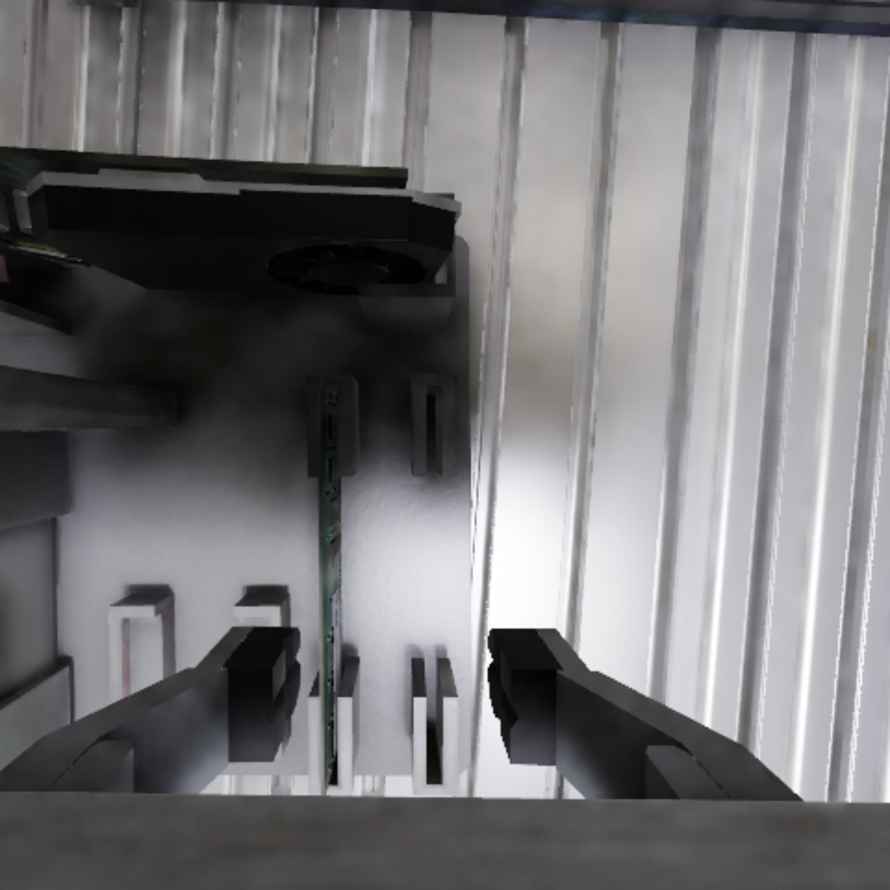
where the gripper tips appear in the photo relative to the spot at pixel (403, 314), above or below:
below
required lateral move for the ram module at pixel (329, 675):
left
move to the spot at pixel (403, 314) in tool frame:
2 mm right / 92 mm up / 37 mm forward
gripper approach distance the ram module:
36 mm
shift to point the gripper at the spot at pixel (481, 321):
35 mm right / 100 mm up
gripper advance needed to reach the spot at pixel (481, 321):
68 mm
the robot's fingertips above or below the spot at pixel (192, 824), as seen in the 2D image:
above
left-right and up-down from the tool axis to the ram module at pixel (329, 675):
23 mm left / 30 mm down
